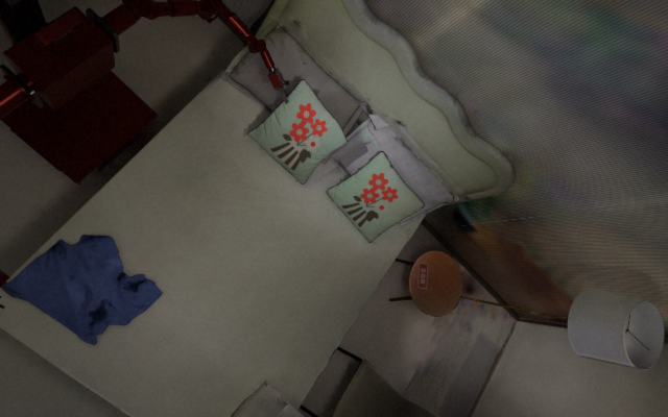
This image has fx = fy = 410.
Input: Tell me if the green cushion at column 299, row 131 is wider than 0.9 meters.
Output: No.
Input: What depth would a depth sensor at the camera report for the round side table at column 430, row 277? (in m)
Output: Its depth is about 2.85 meters.
